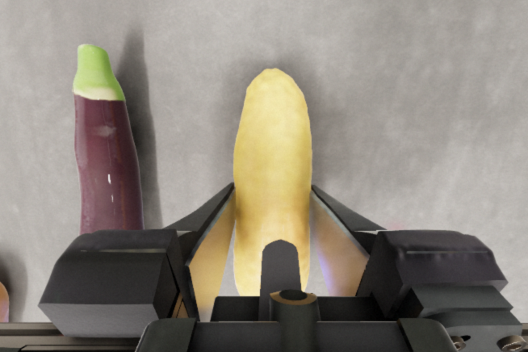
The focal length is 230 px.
- How far is the purple eggplant vegetable at pixel 108,187 from where the fingertips are (millimeters)?
- approx. 102 mm
